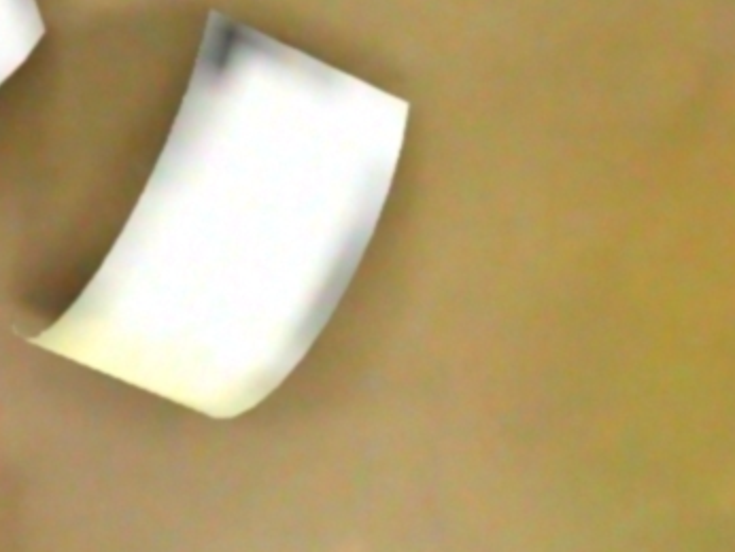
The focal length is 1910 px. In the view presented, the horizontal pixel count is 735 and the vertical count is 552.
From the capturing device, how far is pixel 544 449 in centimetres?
18.4

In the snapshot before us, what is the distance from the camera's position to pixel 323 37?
0.154m

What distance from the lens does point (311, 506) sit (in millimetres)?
187

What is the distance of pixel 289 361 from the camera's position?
0.156m

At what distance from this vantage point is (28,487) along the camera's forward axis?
183 millimetres

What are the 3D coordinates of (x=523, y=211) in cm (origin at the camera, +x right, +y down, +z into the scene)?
(1.3, -0.6, 16.6)

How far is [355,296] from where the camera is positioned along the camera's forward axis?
0.561 feet

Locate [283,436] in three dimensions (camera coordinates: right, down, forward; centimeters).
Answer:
(-0.8, 1.5, 18.1)

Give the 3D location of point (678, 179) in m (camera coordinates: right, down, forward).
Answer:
(0.027, -0.008, 0.166)

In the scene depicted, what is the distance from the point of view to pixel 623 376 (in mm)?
179

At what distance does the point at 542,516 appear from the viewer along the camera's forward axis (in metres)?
0.190

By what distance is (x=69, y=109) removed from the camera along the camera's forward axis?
0.512ft
